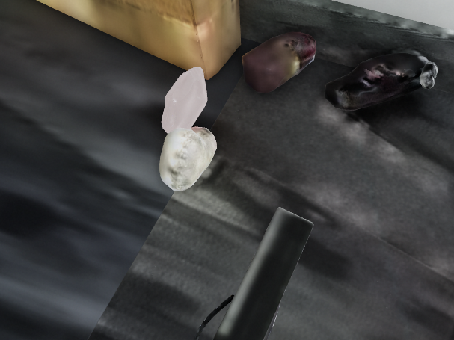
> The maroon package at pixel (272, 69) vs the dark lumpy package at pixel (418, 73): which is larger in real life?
the dark lumpy package
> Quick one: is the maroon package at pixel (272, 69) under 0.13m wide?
yes
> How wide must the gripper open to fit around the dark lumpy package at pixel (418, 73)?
approx. 0.062m
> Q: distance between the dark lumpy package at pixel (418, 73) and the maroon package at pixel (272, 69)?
approx. 0.196m
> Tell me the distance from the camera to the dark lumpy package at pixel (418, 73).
approx. 0.993m
